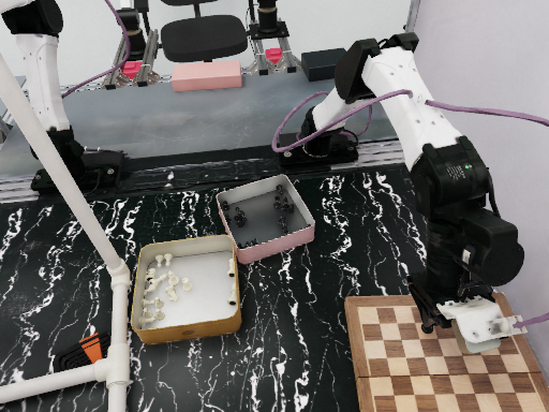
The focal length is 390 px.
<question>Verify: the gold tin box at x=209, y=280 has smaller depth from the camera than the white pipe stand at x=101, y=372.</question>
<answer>no</answer>
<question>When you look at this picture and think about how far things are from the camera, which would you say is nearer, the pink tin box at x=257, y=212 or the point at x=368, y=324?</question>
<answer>the point at x=368, y=324</answer>
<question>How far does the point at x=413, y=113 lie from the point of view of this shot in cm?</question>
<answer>around 51 centimetres</answer>
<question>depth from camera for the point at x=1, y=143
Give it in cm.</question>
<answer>around 111 centimetres</answer>
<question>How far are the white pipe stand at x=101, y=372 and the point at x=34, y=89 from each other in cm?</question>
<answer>around 59 centimetres</answer>
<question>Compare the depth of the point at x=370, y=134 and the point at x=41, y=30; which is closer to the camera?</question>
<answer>the point at x=41, y=30</answer>
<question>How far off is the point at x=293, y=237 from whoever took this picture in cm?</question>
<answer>around 79 centimetres</answer>
